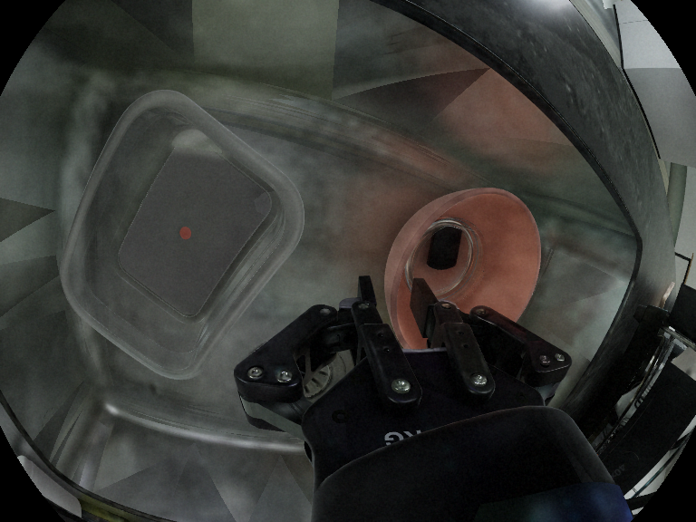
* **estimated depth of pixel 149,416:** 22.8 cm.
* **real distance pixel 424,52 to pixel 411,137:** 11.8 cm.
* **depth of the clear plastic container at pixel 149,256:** 18.5 cm.
